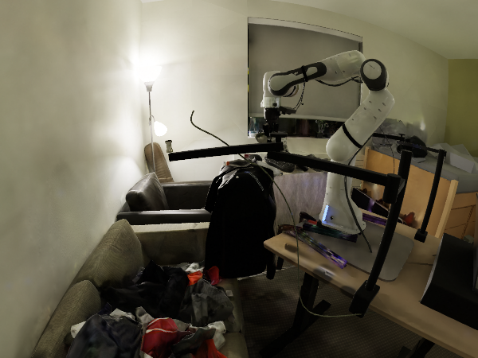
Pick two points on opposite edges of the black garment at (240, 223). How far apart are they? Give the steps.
Real size ≈ 71.2 cm
Edges: (240, 159), (240, 277)
Size in pixels = 277 - 159 = 118 px
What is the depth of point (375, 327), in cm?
135.1
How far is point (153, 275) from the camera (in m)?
1.119
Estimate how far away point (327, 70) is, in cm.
76.6
